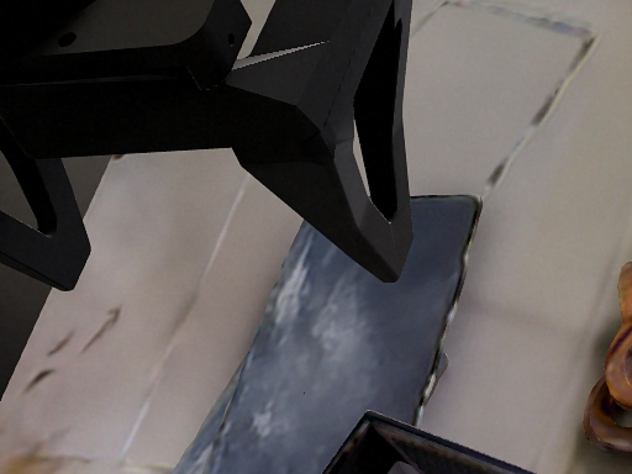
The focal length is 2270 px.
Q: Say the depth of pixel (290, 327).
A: 587 millimeters
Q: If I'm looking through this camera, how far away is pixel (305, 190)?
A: 460 millimeters
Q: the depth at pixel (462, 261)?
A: 576 millimeters
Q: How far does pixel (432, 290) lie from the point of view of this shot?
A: 574 millimeters
